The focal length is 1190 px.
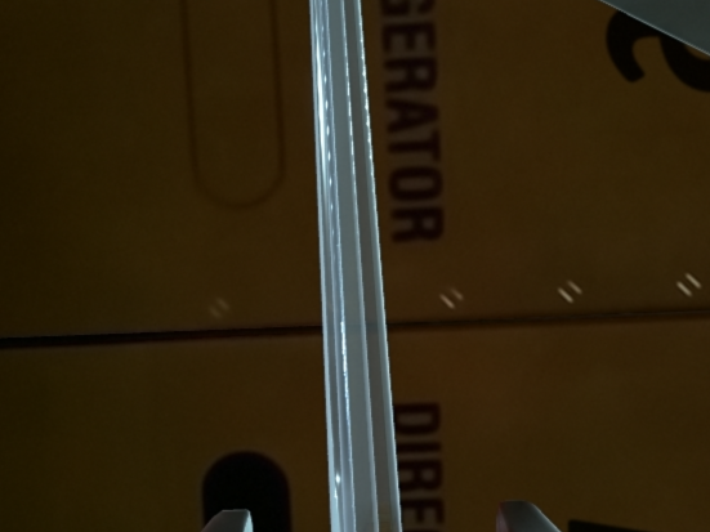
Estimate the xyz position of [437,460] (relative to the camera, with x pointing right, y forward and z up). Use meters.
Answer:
(0.054, 0.778, -0.127)

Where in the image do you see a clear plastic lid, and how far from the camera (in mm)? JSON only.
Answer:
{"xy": [360, 313], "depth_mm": 131}

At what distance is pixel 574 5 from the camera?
2.489 feet

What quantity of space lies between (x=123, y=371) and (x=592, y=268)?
31.2cm

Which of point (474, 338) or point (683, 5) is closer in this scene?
point (683, 5)

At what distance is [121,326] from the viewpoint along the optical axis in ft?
2.535

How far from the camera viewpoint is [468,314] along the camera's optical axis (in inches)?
30.42

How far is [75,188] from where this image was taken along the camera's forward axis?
30.16 inches

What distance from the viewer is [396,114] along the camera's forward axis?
30.05 inches

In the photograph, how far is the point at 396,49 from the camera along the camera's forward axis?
760 mm

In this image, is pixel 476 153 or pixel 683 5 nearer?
pixel 683 5

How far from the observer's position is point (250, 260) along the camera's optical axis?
0.770 m

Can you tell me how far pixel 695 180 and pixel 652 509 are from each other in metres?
0.215

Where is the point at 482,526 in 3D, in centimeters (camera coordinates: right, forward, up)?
(8.4, 78.1, -17.1)

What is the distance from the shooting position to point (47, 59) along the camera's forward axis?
760mm

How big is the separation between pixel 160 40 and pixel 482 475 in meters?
0.349

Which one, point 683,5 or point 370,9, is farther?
point 370,9

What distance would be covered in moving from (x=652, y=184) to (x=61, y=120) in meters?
0.380
